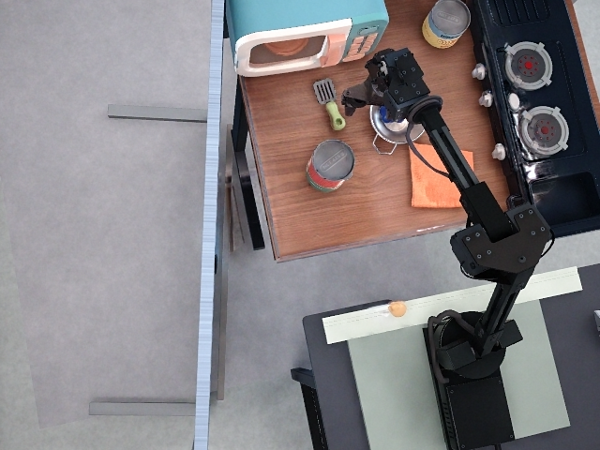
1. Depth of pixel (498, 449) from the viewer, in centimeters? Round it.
110
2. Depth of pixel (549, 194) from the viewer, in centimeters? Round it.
122
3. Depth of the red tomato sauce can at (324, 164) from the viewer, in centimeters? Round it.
112
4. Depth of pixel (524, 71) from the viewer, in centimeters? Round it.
121
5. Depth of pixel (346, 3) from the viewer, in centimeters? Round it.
108
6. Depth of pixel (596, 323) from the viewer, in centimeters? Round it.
122
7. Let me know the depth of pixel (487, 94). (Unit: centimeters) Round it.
121
